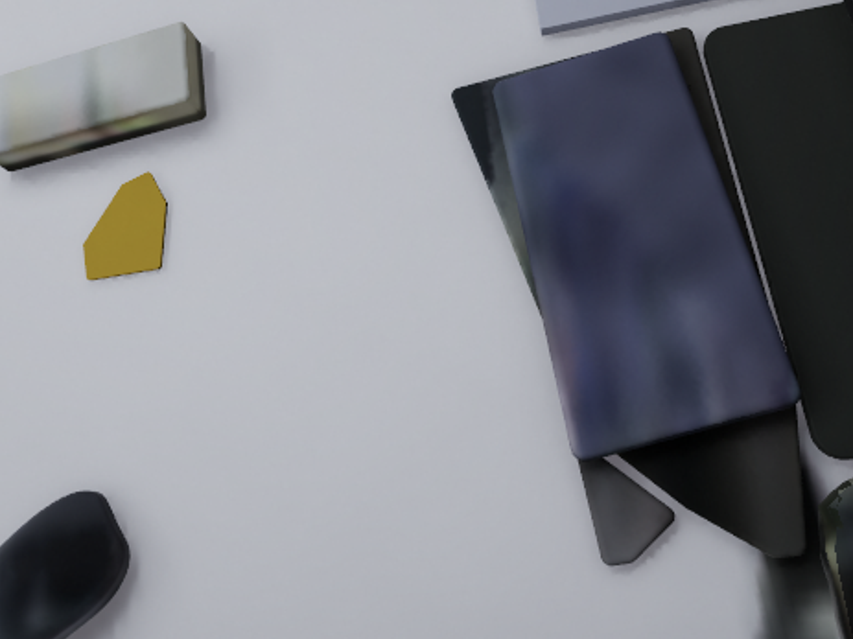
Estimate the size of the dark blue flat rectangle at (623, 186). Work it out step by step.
Physical span ~ 20.0 cm
Edges: (588, 53), (689, 434)
Span in the image = sqrt((689 - 588)**2 + (434 - 53)**2) = 394 px
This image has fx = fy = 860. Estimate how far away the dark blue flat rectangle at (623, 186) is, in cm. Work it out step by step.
Distance from the camera = focal length * physical span / span in the image = 860 * 20.0 / 394 = 43.7 cm
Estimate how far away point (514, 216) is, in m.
0.454
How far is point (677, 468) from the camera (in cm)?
38.7
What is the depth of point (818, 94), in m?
0.434
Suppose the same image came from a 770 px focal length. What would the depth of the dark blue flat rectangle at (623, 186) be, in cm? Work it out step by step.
Distance from the camera = focal length * physical span / span in the image = 770 * 20.0 / 394 = 39.1 cm
